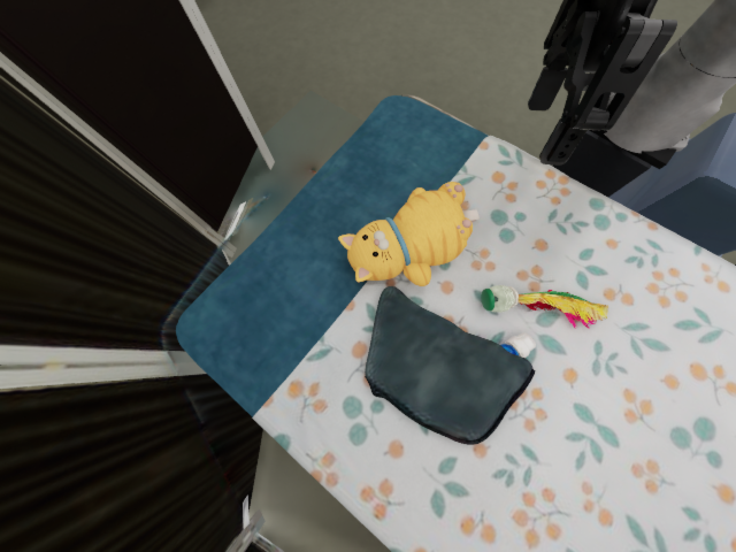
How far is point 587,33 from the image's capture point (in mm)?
194

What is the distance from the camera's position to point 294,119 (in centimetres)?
153.4

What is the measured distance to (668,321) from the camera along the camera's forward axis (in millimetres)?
452

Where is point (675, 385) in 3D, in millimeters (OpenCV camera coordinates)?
(475, 170, 424)

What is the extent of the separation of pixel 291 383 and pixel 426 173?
0.460m

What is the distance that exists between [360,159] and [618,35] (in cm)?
44.3

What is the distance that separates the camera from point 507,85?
1.556 meters

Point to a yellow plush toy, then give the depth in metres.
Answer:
(383, 243), 0.412 metres

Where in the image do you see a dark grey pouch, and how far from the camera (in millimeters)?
(401, 369), 432 millimeters

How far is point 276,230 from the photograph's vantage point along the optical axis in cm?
52.2

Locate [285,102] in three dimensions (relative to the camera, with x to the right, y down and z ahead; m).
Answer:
(-0.469, -0.988, 1.570)

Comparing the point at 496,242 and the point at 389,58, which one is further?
the point at 389,58

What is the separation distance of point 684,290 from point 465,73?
5.403 ft

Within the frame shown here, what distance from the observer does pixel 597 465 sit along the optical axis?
1.305ft

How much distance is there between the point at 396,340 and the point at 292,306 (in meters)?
0.188

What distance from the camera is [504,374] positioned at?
1.302 ft

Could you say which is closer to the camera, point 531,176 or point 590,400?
point 590,400

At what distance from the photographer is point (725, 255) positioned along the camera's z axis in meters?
1.234

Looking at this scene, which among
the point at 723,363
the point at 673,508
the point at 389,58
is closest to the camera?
the point at 673,508

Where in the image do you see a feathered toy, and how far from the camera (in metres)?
[498,297], 0.445 metres
